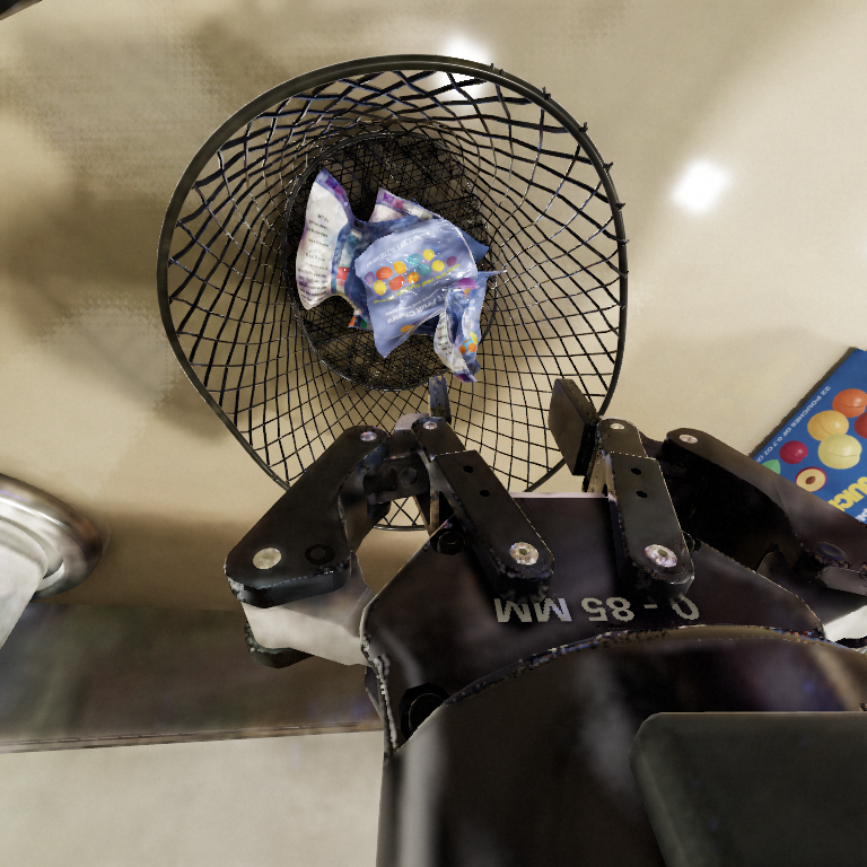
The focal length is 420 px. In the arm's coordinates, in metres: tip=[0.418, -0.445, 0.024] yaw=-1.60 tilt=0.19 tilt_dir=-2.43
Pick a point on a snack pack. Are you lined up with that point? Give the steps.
Snack pack: at (465, 334)
Spot straight below the gripper: (467, 338)
Error right in the picture ~ -0.001 m
Error up in the picture ~ 0.003 m
Picture right, in the arm's axes = (cos(yaw), sin(yaw)) = (cos(-1.60), sin(-1.60)) = (-0.029, -1.000)
Picture up, in the arm's axes = (-sin(yaw), cos(yaw)) = (1.000, -0.029)
Move = error right * picture right + error up * picture up = -0.001 * (-0.029, -1.000) + 0.003 * (1.000, -0.029) = (0.003, 0.001) m
New position = tip + move = (0.418, -0.445) + (0.003, 0.001) = (0.421, -0.444) m
Length of the move = sqrt(0.003**2 + 0.001**2) = 0.003 m
Lined up (within 0.02 m)? 0.003 < 0.02, so yes
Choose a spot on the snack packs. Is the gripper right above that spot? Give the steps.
Snack packs: at (387, 201)
Spot straight below the gripper: (467, 338)
Error right in the picture ~ -0.036 m
Error up in the picture ~ 0.054 m
Picture right, in the arm's axes = (cos(yaw), sin(yaw)) = (cos(-1.60), sin(-1.60)) = (-0.029, -1.000)
Picture up, in the arm's axes = (-sin(yaw), cos(yaw)) = (1.000, -0.029)
Move = error right * picture right + error up * picture up = -0.036 * (-0.029, -1.000) + 0.054 * (1.000, -0.029) = (0.055, 0.034) m
New position = tip + move = (0.418, -0.445) + (0.055, 0.034) = (0.473, -0.411) m
Length of the move = sqrt(0.055**2 + 0.034**2) = 0.065 m
Lined up (within 0.02 m)? 0.065 >= 0.02, so no
